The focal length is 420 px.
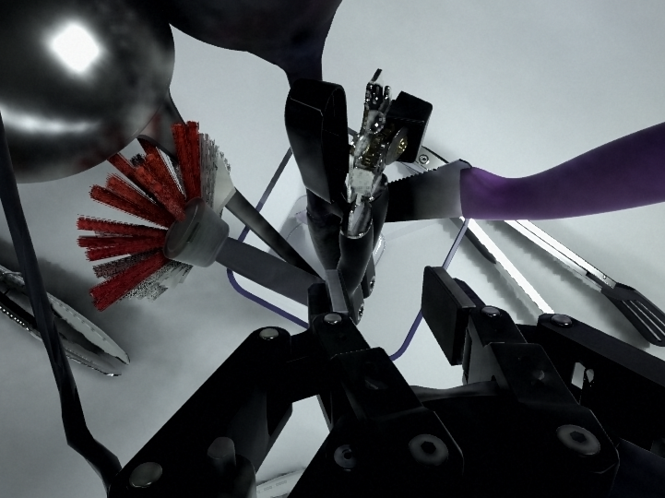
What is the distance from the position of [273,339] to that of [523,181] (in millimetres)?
136

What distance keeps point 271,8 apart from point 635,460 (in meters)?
0.168

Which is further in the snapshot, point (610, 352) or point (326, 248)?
point (326, 248)

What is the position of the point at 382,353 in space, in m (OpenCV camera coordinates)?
(0.012, 0.024, 0.098)

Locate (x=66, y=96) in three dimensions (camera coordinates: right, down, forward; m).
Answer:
(-0.074, -0.043, 0.118)

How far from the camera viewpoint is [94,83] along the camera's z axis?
0.121 m

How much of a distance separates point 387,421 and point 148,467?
4.2 cm

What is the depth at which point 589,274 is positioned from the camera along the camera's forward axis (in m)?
0.397

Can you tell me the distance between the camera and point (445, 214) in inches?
9.47

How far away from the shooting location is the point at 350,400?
88 millimetres

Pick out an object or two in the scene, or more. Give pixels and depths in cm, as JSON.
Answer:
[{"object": "purple handled utensil", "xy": [489, 196], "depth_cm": 20.0}, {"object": "black kitchen utensil", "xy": [322, 171], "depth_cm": 18.7}]

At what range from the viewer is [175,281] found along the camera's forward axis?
0.627 feet

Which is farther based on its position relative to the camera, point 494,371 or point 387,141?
point 387,141

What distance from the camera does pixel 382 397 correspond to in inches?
3.29

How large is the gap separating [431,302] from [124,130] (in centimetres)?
12.1

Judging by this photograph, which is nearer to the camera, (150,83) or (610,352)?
(610,352)

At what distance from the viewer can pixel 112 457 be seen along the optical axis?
0.325 feet

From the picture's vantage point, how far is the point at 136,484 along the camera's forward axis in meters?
0.070
